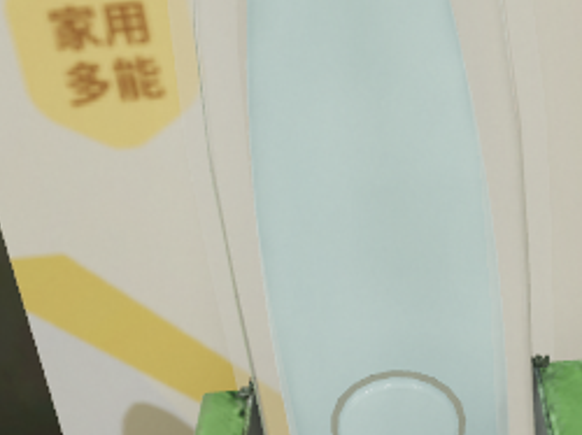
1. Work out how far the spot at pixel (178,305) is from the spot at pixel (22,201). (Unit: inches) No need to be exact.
~1 in
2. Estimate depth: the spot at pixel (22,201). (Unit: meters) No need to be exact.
~0.15 m
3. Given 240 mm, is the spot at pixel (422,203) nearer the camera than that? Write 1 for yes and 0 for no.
1
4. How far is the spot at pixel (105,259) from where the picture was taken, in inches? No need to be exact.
~6 in
